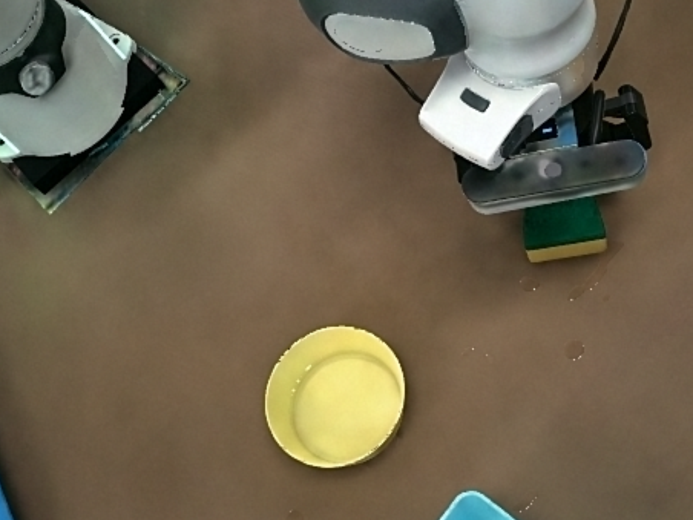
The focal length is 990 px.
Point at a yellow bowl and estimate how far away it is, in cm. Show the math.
Position in the image: (338, 388)
Opposite edges: (335, 327), (335, 467)
Apparent size = 467 - 327 = 140 px
Real size ≈ 11.7 cm
Depth = focal length · real size / apparent size = 990 · 11.7 / 140 = 82.7 cm
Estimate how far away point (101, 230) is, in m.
0.996
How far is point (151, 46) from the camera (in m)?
1.080
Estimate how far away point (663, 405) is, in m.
0.791
